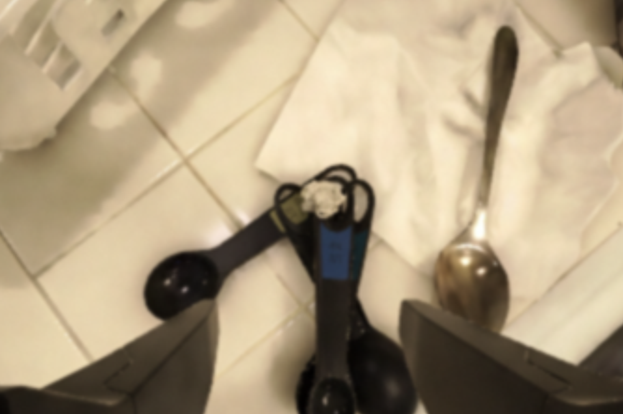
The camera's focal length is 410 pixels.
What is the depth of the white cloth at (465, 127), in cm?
22.5
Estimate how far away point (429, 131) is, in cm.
23.1
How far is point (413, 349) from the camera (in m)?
0.097
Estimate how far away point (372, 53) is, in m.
0.243
